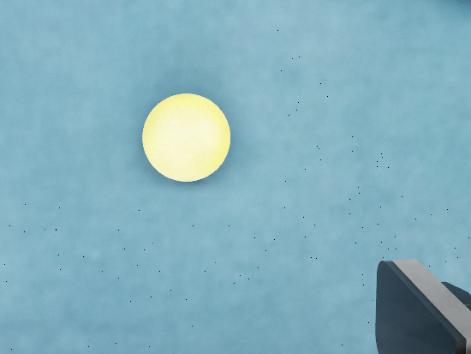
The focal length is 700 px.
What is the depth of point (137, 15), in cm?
43.3
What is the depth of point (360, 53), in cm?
42.8
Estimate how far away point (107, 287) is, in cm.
44.8
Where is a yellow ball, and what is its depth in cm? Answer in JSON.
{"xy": [177, 131], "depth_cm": 38.7}
